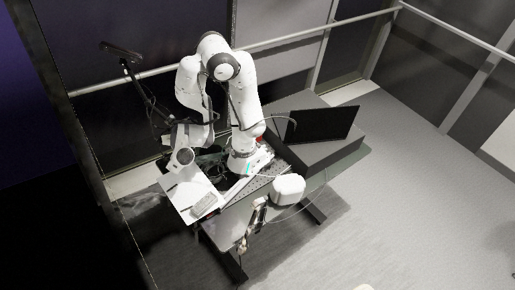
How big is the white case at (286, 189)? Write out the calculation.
Actual size ~ 16.7 cm
Edge pixels: (270, 192), (305, 186)
Size in the image = sqrt((305 - 270)**2 + (192 - 186)**2) = 36 px
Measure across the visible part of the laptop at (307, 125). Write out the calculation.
Actual size ~ 39.4 cm
Edge pixels: (276, 129), (353, 121)
Size in the image = sqrt((353 - 276)**2 + (129 - 121)**2) = 77 px
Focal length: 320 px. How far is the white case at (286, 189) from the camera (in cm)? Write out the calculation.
Depth = focal length * actual size / size in the image = 320 * 16.7 / 36 = 148.4 cm
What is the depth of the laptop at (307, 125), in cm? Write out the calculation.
Depth = focal length * actual size / size in the image = 320 * 39.4 / 77 = 163.7 cm
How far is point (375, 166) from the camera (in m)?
2.821
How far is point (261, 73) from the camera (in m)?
2.647
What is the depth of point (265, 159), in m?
1.676
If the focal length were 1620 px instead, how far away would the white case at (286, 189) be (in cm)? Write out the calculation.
Depth = focal length * actual size / size in the image = 1620 * 16.7 / 36 = 751.5 cm
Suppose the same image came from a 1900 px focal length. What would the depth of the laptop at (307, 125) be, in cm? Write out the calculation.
Depth = focal length * actual size / size in the image = 1900 * 39.4 / 77 = 972.2 cm
